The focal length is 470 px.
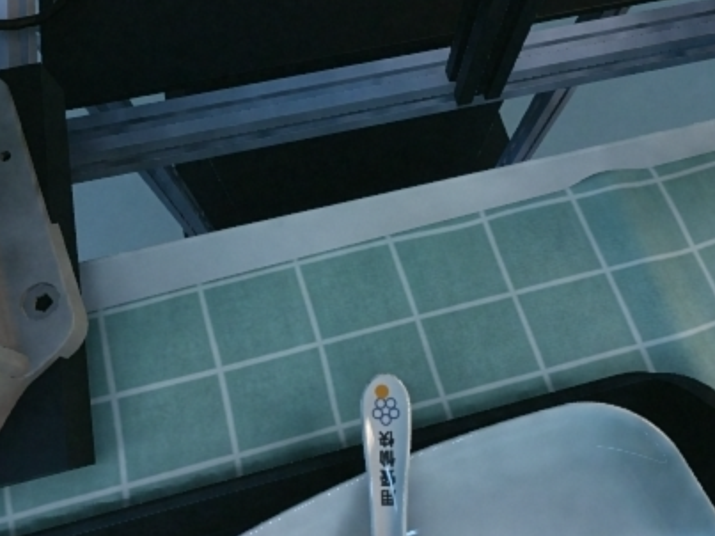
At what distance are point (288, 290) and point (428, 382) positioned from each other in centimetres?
8.1

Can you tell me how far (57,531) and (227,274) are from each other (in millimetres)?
127

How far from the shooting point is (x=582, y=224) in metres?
0.245

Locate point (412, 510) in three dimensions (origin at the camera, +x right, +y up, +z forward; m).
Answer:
(0.022, -0.099, 0.184)

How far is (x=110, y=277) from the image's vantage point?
0.232 meters

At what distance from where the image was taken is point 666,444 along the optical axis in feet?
0.578

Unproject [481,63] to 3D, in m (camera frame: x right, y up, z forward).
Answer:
(0.073, 0.120, 0.285)

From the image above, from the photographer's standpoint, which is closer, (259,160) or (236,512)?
(236,512)

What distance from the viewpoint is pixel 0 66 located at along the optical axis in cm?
28.8

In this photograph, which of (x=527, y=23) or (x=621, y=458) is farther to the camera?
(x=527, y=23)

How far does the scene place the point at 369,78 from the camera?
0.332 m

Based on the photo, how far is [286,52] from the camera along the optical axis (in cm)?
32.5

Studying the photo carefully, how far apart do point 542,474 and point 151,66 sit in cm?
33.3

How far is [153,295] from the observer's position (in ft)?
0.751

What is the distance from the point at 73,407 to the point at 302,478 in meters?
0.102

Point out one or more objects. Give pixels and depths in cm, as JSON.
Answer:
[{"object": "black cable", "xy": [25, 20], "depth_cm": 30.2}]

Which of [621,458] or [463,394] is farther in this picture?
[463,394]

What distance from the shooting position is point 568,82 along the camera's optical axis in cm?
35.8
